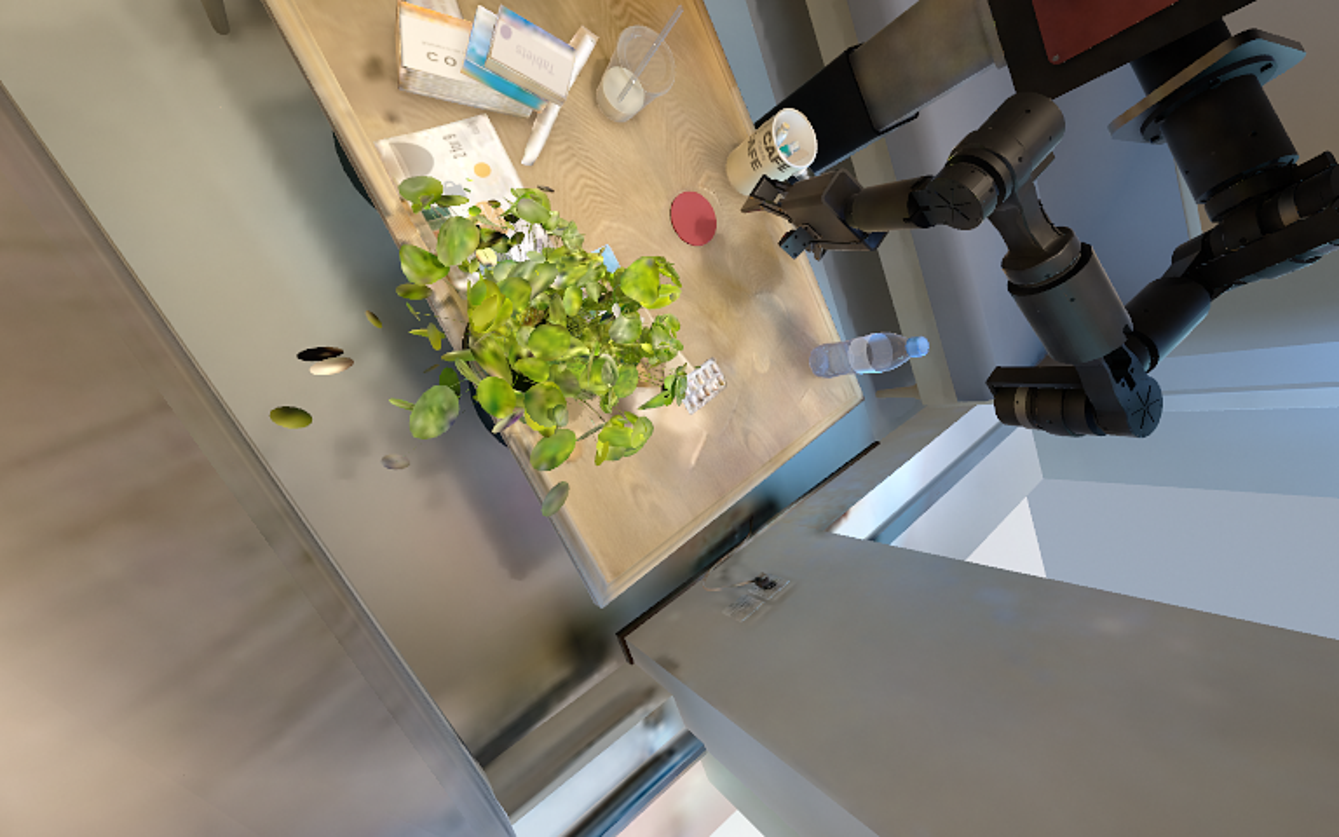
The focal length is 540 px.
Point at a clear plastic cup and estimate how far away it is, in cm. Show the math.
Location: (619, 100)
Opposite edges: (608, 65), (669, 89)
Size in pixels = sqrt((669 - 608)^2 + (89 - 65)^2) = 66 px
Physical size: about 8.8 cm
Distance from the camera = focal length * physical size / size in pixels = 540 * 8.8 / 66 = 72.0 cm
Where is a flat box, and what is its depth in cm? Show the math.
Location: (550, 63)
Opposite edges: (516, 83), (544, 31)
Size in pixels = sqrt((544 - 516)^2 + (83 - 31)^2) = 59 px
Physical size: about 7.3 cm
Distance from the camera = focal length * physical size / size in pixels = 540 * 7.3 / 59 = 66.8 cm
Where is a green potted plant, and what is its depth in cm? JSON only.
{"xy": [532, 340], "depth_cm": 53.0}
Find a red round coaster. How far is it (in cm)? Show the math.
Location: (686, 210)
Opposite edges: (693, 191), (693, 245)
Size in pixels = 245 - 191 = 54 px
Physical size: about 8.9 cm
Distance from the camera = focal length * physical size / size in pixels = 540 * 8.9 / 54 = 89.0 cm
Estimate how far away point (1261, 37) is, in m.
0.61
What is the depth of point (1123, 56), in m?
0.69
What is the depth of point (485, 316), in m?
0.44
